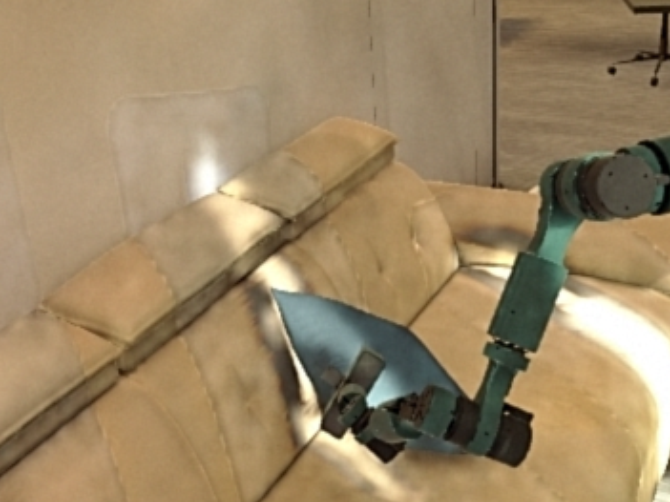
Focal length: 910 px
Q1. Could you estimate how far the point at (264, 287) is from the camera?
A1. ~6.6 feet

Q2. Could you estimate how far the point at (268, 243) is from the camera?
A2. ~6.9 feet

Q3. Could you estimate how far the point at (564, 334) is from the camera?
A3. ~7.4 feet

